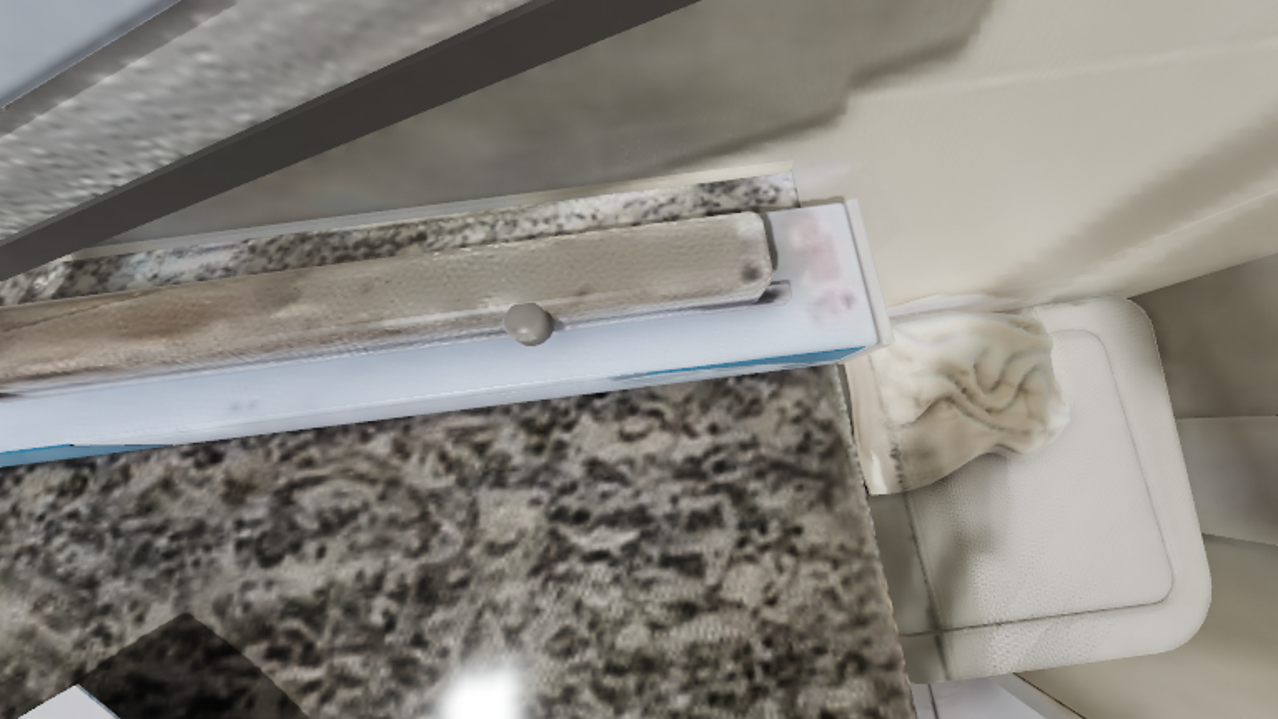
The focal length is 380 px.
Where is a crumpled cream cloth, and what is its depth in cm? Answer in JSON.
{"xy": [999, 361], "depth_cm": 34.8}
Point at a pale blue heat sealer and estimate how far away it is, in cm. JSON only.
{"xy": [688, 325], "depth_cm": 10.9}
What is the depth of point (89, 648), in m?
0.122
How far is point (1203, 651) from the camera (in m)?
0.415
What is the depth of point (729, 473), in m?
0.126
